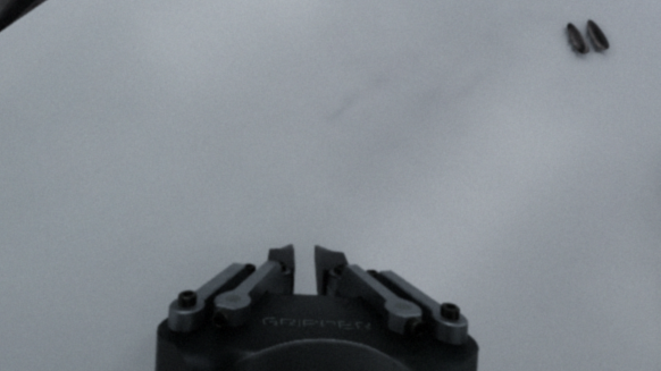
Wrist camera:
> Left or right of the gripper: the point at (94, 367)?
left
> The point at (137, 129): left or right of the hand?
left
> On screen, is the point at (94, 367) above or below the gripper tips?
below
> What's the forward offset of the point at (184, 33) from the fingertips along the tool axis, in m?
around 0.107 m
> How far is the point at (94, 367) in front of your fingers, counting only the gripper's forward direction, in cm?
around 2.0 cm
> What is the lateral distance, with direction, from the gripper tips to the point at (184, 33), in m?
0.101 m left
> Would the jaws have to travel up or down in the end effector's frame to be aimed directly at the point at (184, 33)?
up
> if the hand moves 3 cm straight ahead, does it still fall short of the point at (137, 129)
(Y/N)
Y
